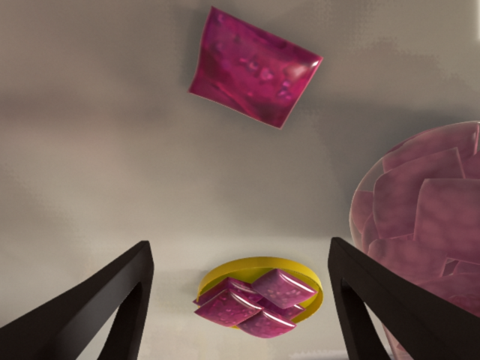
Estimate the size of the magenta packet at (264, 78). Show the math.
Actual size ≈ 5.3 cm
Opposite edges: (198, 48), (300, 95)
Size in pixels = √((300 − 198)² + (95 − 48)²) = 112 px
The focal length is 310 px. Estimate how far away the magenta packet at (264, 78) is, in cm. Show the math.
Depth = focal length × actual size ÷ size in pixels = 310 × 5.3 ÷ 112 = 14.7 cm
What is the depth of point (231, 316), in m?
0.268
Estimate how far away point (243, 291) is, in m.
0.269
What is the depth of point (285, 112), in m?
0.159
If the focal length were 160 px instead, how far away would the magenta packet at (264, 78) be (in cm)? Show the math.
Depth = focal length × actual size ÷ size in pixels = 160 × 5.3 ÷ 112 = 7.6 cm
